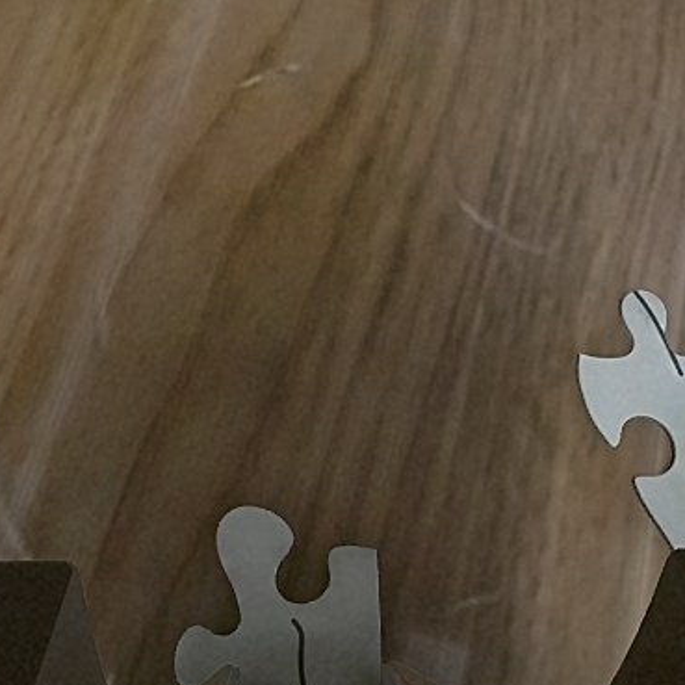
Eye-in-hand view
Depth of the spot at pixel column 628, row 223 from the viewer? Tell me briefly.
Answer: Looks like 19.1 cm.
How far is the spot at pixel column 121, row 481 from me, looking through this camera? Tell me briefly.
Answer: 17.0 cm from the camera.
What's the range from the camera to the spot at pixel column 160, row 370? Tell me briefly.
Answer: Roughly 17.6 cm from the viewpoint.
depth of the spot at pixel column 88, row 574
Answer in a sentence.
Answer: The depth is 16.5 cm.
What's the camera's distance to the spot at pixel column 80, row 140? Tell me briefly.
Answer: 19.0 cm.
